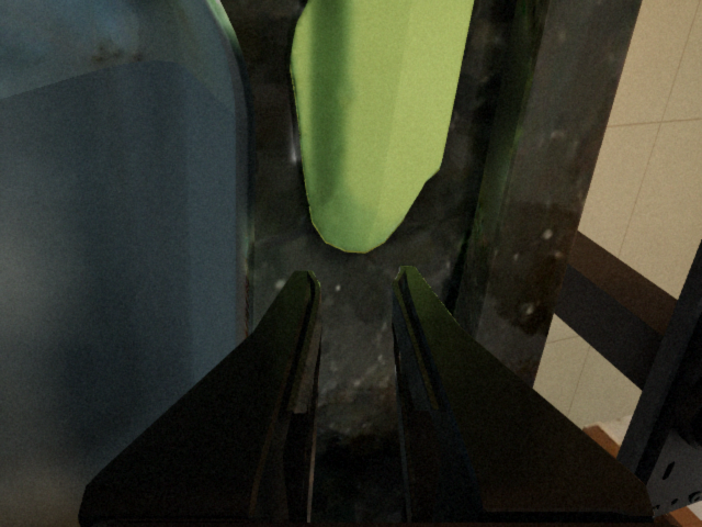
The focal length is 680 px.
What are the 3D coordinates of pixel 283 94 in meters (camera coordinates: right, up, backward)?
(-0.024, 0.059, -0.238)

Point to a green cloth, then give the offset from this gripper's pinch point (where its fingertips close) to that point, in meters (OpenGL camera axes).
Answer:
(386, 141), offset (0.011, 0.052, -0.092)

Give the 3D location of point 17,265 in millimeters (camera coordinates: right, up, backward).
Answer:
(-187, -1, -380)

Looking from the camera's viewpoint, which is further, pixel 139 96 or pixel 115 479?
pixel 139 96

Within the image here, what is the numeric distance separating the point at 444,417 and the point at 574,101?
0.678ft

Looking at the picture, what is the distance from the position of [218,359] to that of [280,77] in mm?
170

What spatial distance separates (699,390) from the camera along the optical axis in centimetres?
37.0

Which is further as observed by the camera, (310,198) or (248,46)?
(310,198)

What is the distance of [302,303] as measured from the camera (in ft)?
0.431

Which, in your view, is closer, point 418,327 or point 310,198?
point 418,327

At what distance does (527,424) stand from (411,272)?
0.059m

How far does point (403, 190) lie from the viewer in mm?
264

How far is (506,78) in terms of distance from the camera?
10.57 inches

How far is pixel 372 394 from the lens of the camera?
0.332 metres

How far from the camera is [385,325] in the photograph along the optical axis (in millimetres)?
313

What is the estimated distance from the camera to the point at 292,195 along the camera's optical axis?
0.260 metres

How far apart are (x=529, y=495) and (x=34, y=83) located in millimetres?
335

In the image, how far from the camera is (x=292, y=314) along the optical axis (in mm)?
126
